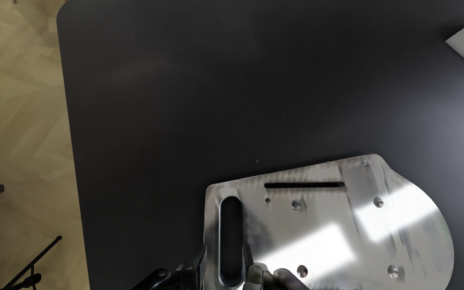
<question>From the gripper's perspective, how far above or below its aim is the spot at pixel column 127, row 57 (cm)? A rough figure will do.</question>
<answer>25 centimetres up</answer>
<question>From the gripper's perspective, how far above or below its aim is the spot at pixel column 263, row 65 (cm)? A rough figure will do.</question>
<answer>24 centimetres up</answer>
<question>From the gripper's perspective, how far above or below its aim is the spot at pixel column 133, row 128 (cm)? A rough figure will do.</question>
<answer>14 centimetres up</answer>
